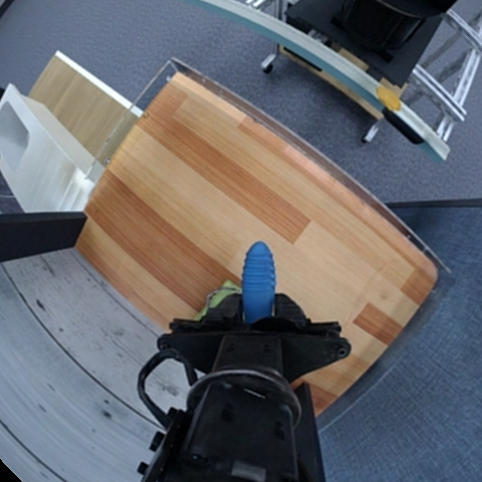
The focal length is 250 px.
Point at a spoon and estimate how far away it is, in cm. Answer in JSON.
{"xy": [261, 300], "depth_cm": 16.1}
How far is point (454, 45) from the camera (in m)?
0.821
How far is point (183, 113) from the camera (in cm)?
24.4
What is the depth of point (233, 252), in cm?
24.8
